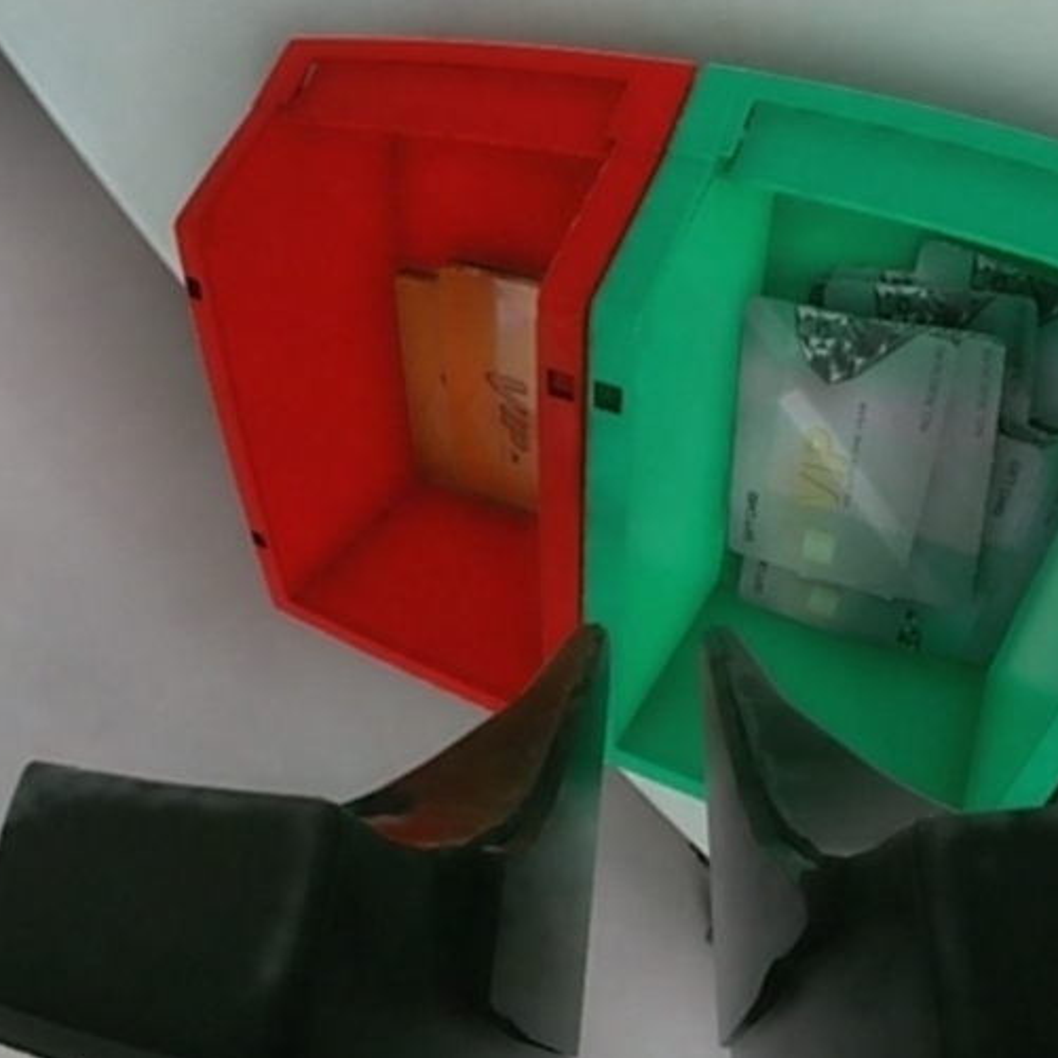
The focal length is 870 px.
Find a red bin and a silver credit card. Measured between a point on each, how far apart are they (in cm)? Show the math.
Red bin: pixel (311, 294), depth ≈ 24.3 cm
Silver credit card: pixel (826, 427), depth ≈ 22.3 cm
Gap across the image ≈ 15.1 cm
Depth gap = 24.3 - 22.3 = 2.0 cm
Straight-line distance = √(gap across the image² + depth gap²) = √(15.1² + 2.0²) = 15.2 cm
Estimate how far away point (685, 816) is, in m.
0.400
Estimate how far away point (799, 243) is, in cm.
21.3
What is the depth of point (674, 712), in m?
0.251
